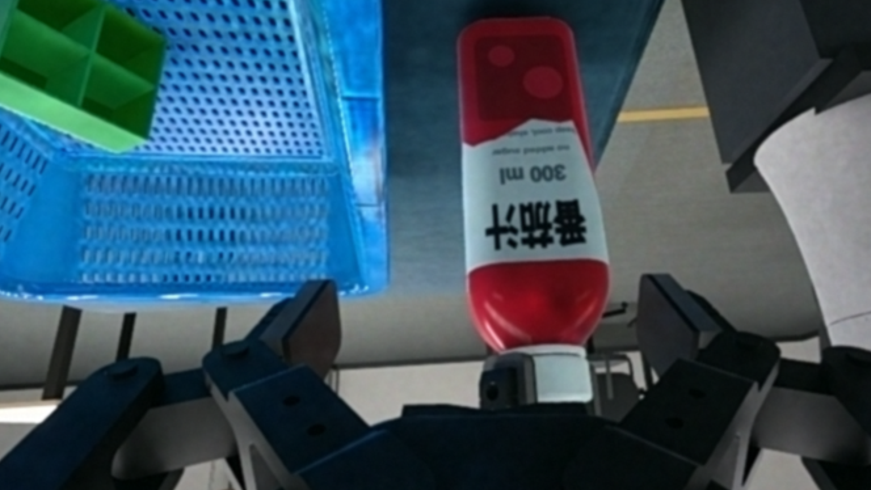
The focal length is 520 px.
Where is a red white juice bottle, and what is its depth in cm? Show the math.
Position in the image: (558, 246)
Opposite edges: (463, 187), (595, 180)
Size in pixels = sqrt((595 - 463)**2 + (187 - 180)**2) = 132 px
Actual size ~ 5.9 cm
Depth = focal length * actual size / size in pixels = 520 * 5.9 / 132 = 23.2 cm
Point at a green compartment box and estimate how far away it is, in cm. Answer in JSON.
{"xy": [28, 49], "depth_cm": 23.5}
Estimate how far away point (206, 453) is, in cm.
10.0
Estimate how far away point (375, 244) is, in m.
0.304
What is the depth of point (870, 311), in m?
0.327
